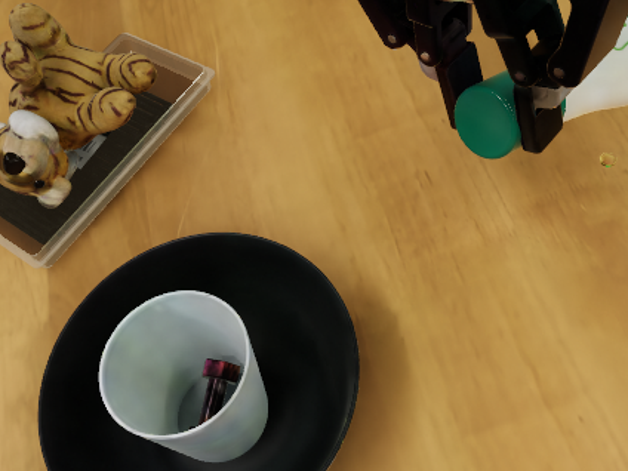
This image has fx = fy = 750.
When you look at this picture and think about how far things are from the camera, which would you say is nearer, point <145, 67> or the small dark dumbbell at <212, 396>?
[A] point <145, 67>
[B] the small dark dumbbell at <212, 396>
[B] the small dark dumbbell at <212, 396>
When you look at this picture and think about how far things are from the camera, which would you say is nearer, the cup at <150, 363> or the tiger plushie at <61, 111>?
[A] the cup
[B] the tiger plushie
[A] the cup
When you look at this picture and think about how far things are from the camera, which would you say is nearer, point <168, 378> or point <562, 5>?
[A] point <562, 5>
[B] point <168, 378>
[B] point <168, 378>
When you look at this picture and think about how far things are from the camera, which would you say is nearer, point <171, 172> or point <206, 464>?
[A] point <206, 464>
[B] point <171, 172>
[A] point <206, 464>
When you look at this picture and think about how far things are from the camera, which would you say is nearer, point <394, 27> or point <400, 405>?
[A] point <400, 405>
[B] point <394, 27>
[B] point <394, 27>
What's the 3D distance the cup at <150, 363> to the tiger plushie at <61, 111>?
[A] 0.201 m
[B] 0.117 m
[A] 0.201 m
